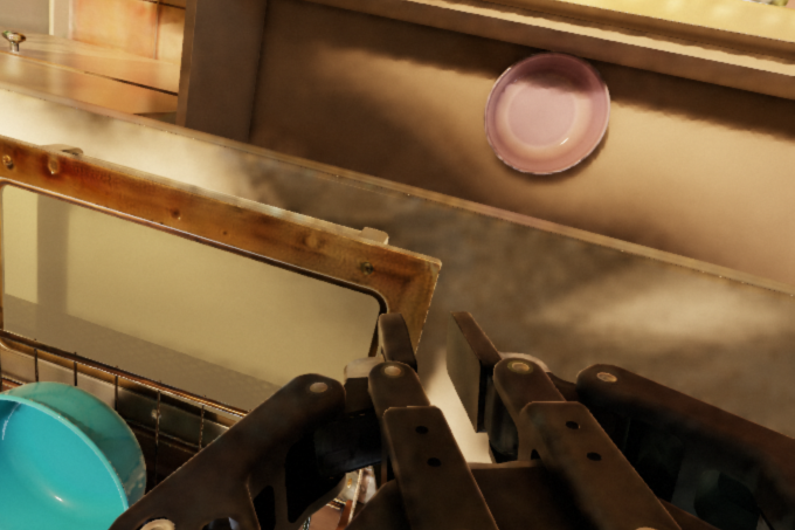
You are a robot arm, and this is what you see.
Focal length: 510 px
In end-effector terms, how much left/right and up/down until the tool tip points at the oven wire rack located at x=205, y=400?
Left by 0.096m; down by 0.073m
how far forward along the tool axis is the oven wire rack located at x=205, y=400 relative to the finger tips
0.086m
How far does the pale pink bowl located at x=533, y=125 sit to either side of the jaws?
Right by 0.187m
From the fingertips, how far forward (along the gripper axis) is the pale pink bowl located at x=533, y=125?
0.387m
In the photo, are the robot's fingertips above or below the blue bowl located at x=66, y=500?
Above
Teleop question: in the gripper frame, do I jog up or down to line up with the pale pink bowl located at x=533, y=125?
Up
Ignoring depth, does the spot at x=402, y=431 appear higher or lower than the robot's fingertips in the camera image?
Lower
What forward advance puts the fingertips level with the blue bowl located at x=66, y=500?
0.116m
